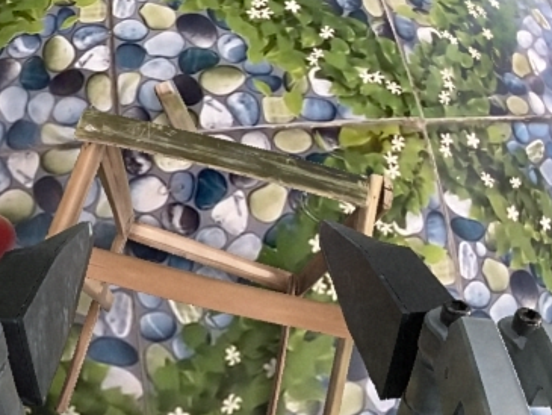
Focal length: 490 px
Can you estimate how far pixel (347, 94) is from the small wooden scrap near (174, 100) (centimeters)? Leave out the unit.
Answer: 23
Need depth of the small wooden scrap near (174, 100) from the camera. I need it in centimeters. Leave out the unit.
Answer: 57
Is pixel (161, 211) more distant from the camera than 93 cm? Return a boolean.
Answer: false
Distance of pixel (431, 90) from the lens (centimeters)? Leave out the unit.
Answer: 68
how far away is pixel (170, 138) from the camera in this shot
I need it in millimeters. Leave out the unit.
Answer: 327
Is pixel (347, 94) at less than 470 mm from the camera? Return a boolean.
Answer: false
